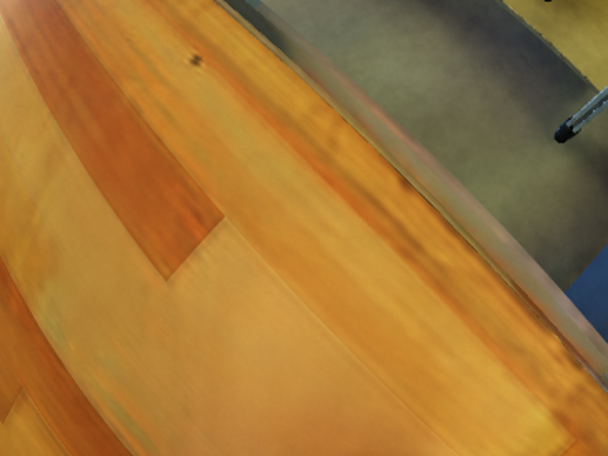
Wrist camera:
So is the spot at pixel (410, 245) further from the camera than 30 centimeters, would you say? no
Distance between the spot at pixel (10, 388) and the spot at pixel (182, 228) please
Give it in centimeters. Roughly 11.6 centimeters.
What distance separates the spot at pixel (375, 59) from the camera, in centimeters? Its depth is about 69.6 centimeters.
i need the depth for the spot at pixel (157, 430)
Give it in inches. About 5.3 inches from the camera.
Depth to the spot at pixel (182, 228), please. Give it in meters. 0.141 meters or so.
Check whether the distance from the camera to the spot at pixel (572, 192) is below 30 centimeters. no
